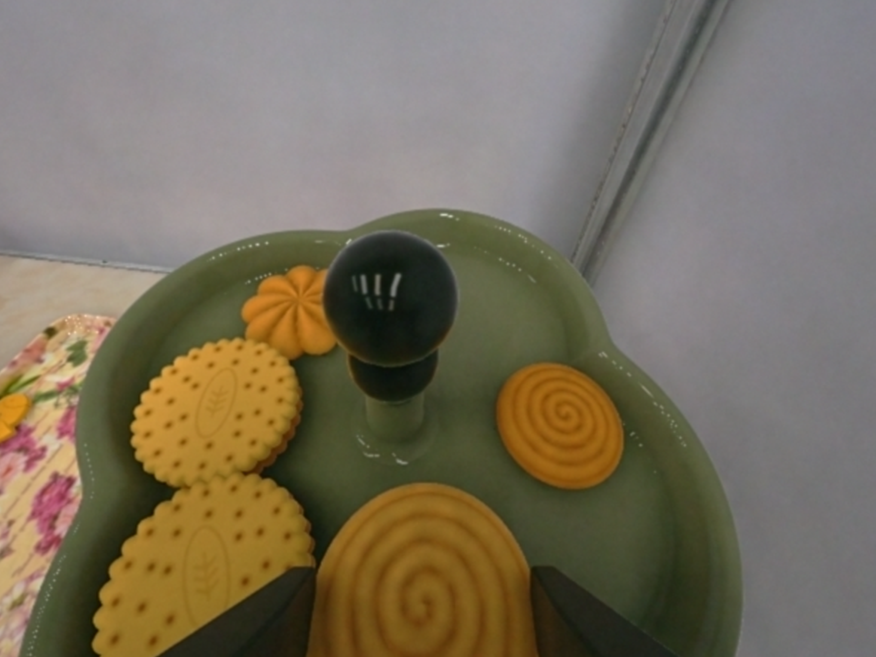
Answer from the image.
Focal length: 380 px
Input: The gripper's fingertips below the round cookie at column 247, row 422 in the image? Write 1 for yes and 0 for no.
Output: 1
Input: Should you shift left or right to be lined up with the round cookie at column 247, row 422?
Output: left
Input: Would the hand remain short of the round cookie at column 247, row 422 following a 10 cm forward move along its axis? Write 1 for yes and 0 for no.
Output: 0
